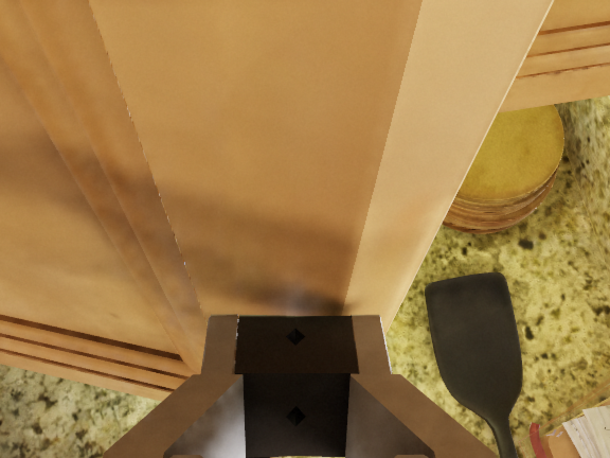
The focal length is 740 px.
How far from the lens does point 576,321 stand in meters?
0.84

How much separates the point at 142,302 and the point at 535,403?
27.38 inches

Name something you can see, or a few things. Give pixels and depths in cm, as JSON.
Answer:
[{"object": "black spatula", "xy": [477, 341], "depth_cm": 81.9}, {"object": "round brown mat", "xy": [474, 219], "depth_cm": 83.4}]

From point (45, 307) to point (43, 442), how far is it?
612 millimetres

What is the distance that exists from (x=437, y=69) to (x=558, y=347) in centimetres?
82.4

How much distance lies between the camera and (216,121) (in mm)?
76

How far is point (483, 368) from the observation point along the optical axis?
2.668 ft

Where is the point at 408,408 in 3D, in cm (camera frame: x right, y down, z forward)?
(1.4, 2.5, 10.3)

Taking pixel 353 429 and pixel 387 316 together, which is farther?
pixel 387 316

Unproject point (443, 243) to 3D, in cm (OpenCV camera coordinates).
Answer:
(16.3, 1.7, 87.3)

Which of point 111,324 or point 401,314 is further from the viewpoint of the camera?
point 401,314

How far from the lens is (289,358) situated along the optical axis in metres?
0.11

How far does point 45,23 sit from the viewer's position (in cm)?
7.1

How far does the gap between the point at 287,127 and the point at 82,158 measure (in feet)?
0.15

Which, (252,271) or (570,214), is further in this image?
(570,214)

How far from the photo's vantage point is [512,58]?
0.07 m

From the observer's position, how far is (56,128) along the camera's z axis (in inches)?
3.97

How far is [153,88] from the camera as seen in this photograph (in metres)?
0.07
